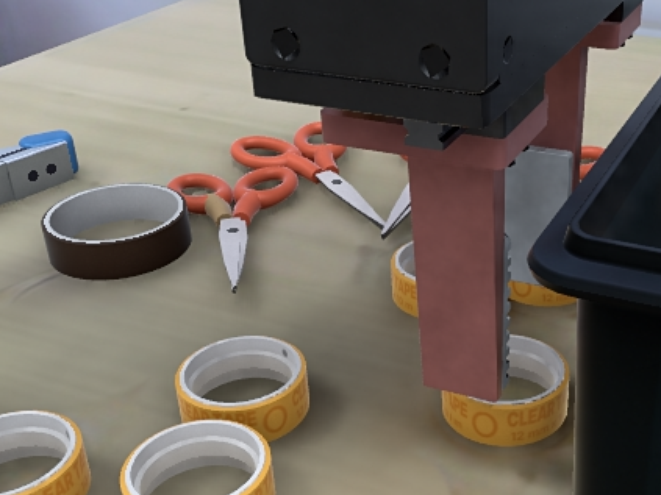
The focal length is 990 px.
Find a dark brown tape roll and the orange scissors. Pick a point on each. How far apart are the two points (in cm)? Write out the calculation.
Dark brown tape roll: pixel (114, 261), depth ≈ 32.9 cm
Orange scissors: pixel (319, 167), depth ≈ 39.6 cm
Difference across the image ≈ 6.9 cm
Depth difference = 39.6 - 32.9 = 6.7 cm
Straight-line distance = √(difference across the image² + depth difference²) = √(6.9² + 6.7²) = 9.6 cm
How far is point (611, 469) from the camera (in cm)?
20.6
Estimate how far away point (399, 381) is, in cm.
28.3
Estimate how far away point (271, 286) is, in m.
0.33
